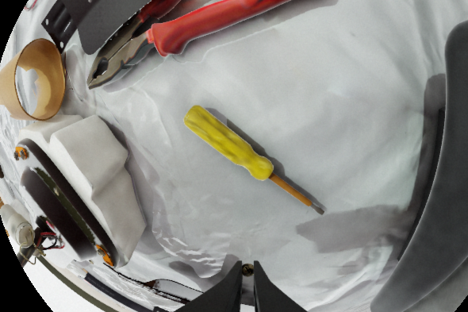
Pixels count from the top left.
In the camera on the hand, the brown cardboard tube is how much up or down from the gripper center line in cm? Up 15.3 centimeters.
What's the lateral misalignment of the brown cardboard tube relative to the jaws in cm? Left 22.1 centimeters.
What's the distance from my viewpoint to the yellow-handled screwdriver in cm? 11.4 centimeters.
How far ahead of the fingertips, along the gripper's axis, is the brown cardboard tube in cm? 1.4 centimeters.
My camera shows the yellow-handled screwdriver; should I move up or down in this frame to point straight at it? Up.
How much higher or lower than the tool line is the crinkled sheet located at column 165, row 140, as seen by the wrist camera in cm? Up 8.6 centimeters.
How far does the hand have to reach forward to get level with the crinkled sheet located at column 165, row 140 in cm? 2.4 centimeters.
